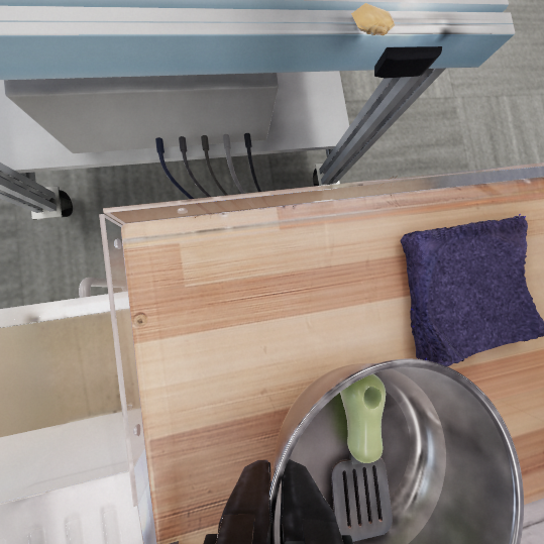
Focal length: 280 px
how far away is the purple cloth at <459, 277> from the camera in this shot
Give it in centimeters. About 19.6 centimeters from the camera.
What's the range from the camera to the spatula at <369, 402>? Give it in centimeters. Around 14.8 centimeters.
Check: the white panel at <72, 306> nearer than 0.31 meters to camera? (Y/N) Y
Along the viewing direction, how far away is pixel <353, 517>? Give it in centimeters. Somewhere near 15.3 centimeters.
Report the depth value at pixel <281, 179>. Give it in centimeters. Close to 74.3 centimeters.
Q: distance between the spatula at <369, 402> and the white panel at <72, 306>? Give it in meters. That's roughly 0.250 meters.
